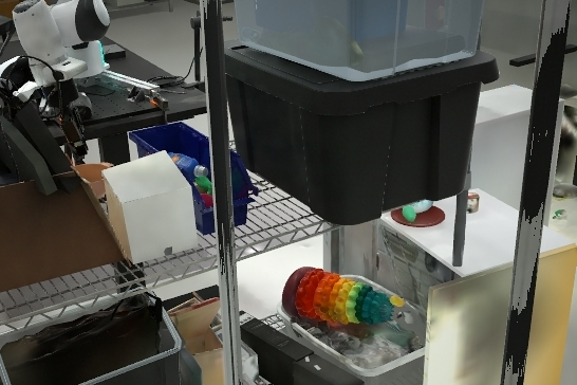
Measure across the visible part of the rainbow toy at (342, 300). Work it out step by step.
Actual size ~ 11.3 cm
Edges: (339, 321), (346, 279)
Size in pixels = sqrt((346 - 339)**2 + (321 - 279)**2) = 43 px
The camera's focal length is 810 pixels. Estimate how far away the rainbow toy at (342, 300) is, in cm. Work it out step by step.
Distance from the camera = focal length * actual size / size in pixels = 810 * 11.3 / 43 = 212.9 cm
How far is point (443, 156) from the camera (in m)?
1.69
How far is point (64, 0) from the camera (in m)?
2.30
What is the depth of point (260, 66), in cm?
170.3
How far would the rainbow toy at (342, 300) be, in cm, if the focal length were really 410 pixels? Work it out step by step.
Distance from the camera = focal length * actual size / size in pixels = 410 * 11.3 / 43 = 107.7 cm
